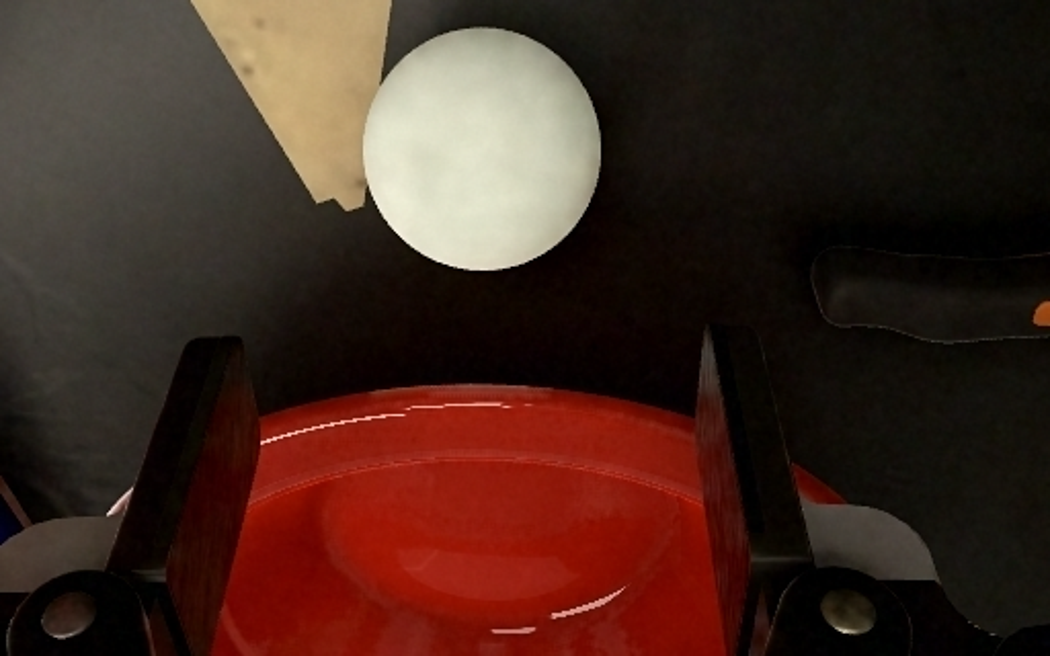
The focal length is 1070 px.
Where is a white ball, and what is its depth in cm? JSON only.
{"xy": [472, 181], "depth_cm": 16.1}
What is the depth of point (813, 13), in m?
0.18
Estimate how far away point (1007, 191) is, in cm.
20.9
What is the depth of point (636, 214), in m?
0.21
